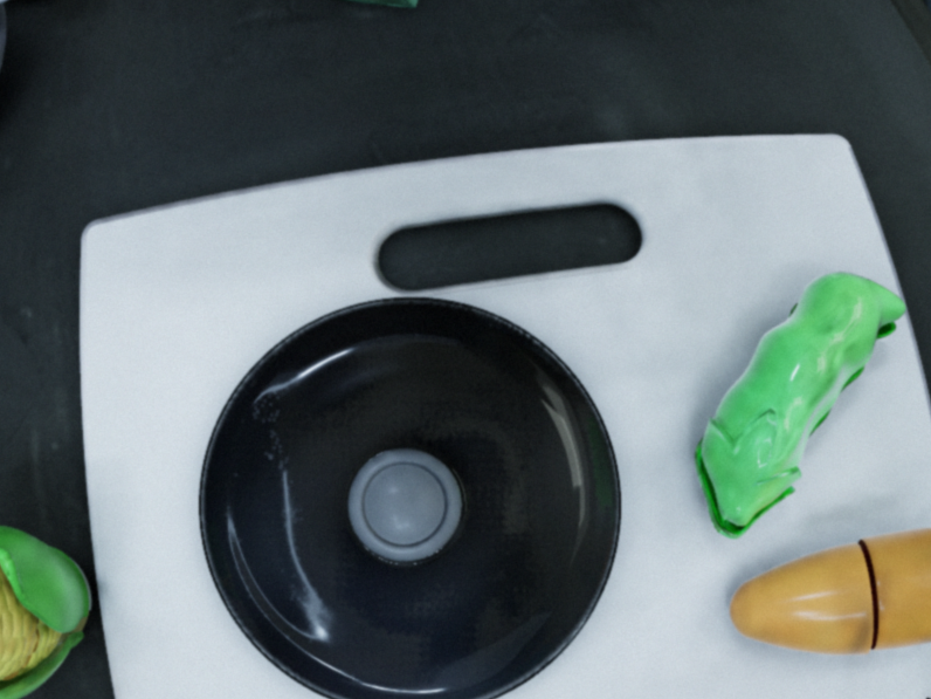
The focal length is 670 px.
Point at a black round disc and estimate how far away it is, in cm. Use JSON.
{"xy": [401, 494], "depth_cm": 15.6}
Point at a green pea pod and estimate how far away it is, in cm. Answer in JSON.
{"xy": [795, 382], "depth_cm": 15.5}
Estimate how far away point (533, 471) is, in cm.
17.2
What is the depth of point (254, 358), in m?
0.193
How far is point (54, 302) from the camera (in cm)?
20.5
